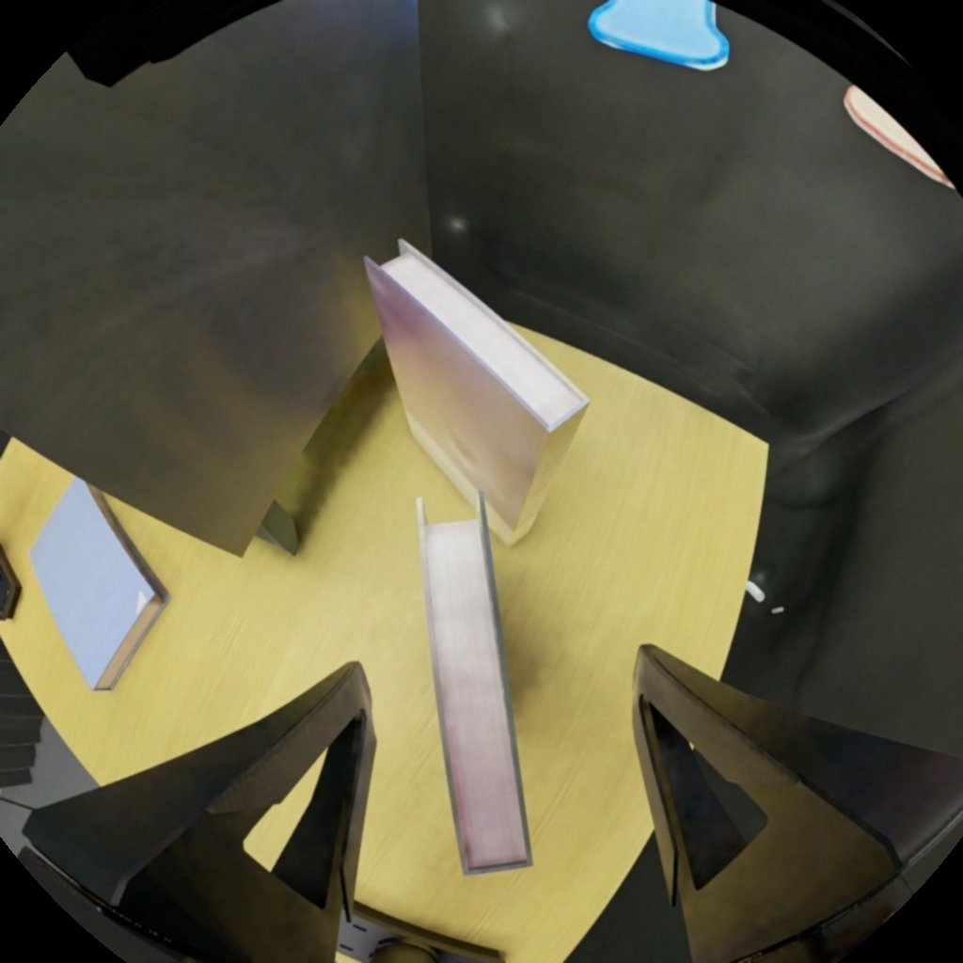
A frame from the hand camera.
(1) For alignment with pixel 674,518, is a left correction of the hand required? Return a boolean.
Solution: False
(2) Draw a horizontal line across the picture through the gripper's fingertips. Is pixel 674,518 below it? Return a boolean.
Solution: False.
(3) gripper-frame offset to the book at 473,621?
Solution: 0.7 centimeters left, then 2.2 centimeters down, then 5.4 centimeters forward.
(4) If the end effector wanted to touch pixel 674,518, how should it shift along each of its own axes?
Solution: 20.3 centimeters right, then 8.9 centimeters down, then 30.6 centimeters forward.
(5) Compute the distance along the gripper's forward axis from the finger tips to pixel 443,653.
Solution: 4.6 centimeters.
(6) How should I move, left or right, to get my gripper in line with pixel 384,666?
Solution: Left.
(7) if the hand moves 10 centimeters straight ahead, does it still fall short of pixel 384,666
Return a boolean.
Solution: True
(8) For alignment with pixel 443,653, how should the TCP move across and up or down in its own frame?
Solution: 1.8 centimeters left, then 3.1 centimeters down.
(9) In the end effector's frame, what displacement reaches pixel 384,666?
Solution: 9.4 centimeters left, then 19.5 centimeters down, then 20.9 centimeters forward.
